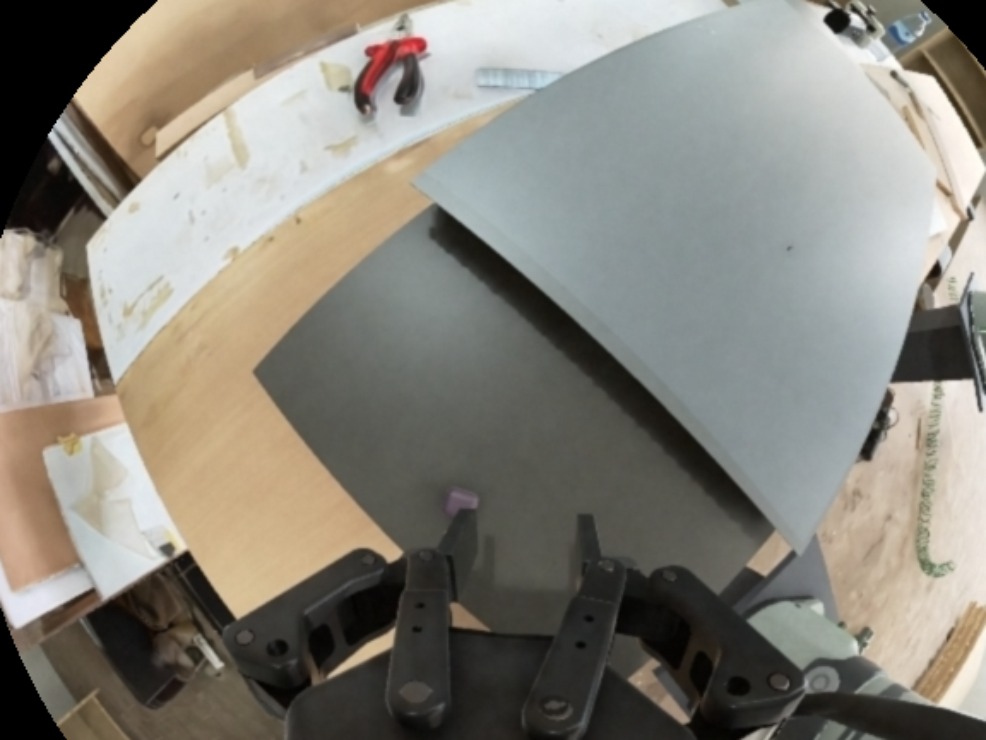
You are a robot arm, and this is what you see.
Query: Tell me the sideways offset of the grey board at [639, 223] relative to the end effector.
Result: 5.7 centimetres right.
Query: Tell me the sideways offset of pixel [716, 333] relative to the end effector.
Result: 10.0 centimetres right.
Query: Tell me the sideways offset of pixel [365, 653] relative to the end effector.
Result: 14.6 centimetres left.
Query: How far to go forward till I'm level with pixel [365, 653]?
Result: 6.8 centimetres.
Query: Estimate depth: the blue-grey strip at [538, 83].
Result: 27.3 centimetres.
Query: Depth estimate for pixel [528, 316], please.
Result: 22.1 centimetres.
